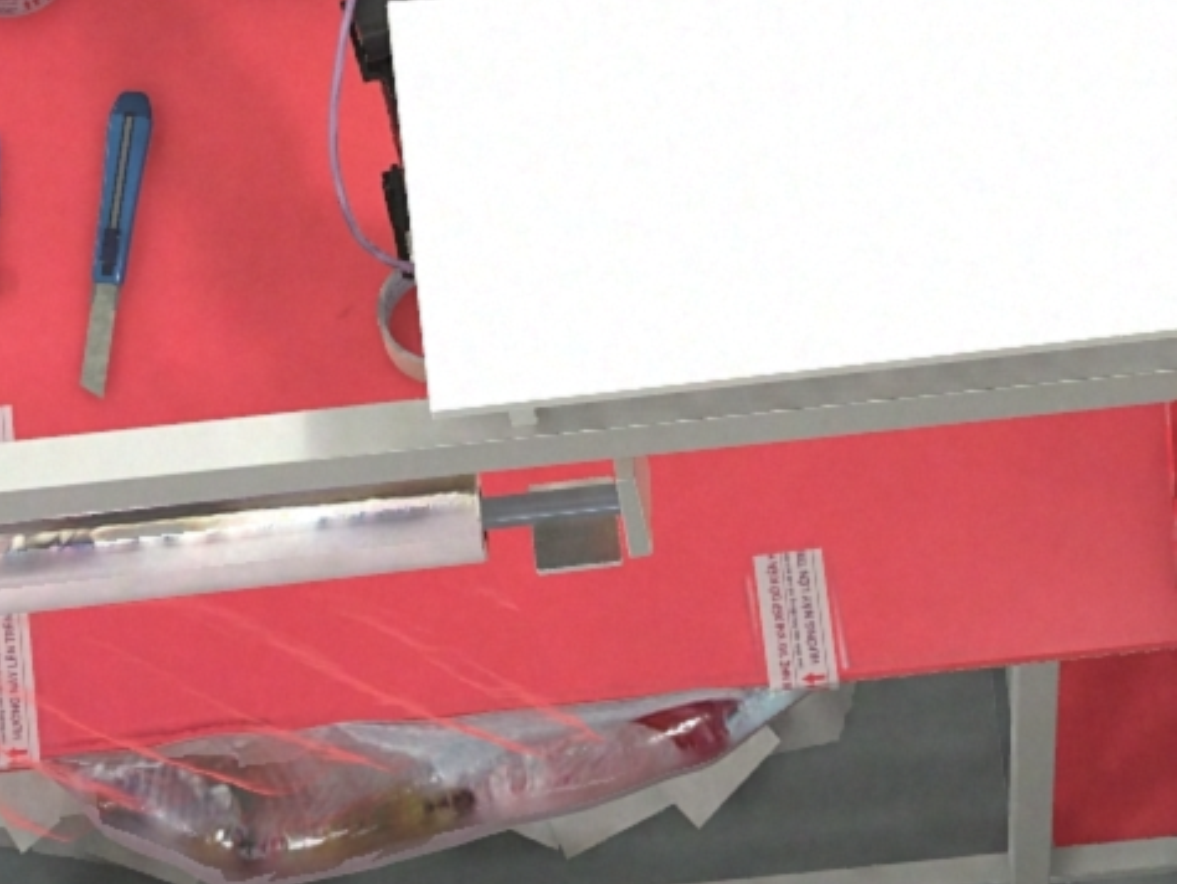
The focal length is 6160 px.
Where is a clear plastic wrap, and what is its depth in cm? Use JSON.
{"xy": [336, 835], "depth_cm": 432.6}
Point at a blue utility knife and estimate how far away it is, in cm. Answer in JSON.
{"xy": [130, 117], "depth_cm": 452.7}
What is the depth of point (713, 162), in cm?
361.4
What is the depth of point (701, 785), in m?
5.136
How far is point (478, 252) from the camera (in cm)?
361.2
